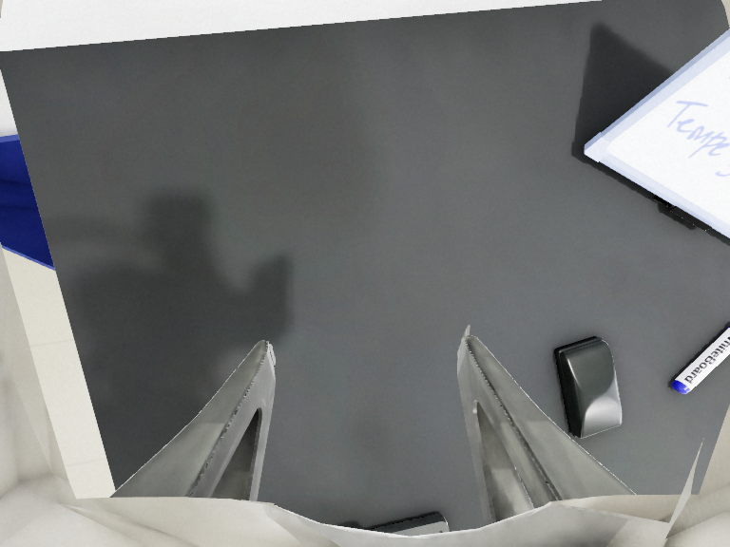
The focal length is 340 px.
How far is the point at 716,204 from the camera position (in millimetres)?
349

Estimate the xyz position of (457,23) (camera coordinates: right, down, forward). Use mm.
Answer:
(90, -244, 327)

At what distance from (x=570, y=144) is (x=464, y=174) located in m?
0.120

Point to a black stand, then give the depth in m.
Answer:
[675,211], 0.363 m

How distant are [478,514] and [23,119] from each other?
0.613 meters

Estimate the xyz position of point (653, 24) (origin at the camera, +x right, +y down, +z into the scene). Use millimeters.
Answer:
(300, -260, 350)

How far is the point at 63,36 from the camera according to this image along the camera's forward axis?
0.919ft

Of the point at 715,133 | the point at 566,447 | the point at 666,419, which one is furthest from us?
the point at 666,419

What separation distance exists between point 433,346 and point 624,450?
281 mm

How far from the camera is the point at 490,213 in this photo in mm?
354

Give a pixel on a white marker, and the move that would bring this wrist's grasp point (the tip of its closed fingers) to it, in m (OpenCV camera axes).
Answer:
(715, 359), offset (0.405, 0.074, 0.278)

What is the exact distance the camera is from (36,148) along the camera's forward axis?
299 mm

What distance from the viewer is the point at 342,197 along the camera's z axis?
335mm

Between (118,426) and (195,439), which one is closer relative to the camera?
(195,439)

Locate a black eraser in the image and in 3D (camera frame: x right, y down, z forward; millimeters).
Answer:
(604, 408), at (264, 149, 371)

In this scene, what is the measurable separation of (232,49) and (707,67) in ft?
1.285

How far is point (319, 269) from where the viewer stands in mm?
341

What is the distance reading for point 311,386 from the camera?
0.355 metres

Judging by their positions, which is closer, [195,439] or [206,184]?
[195,439]

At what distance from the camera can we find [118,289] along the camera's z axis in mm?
321
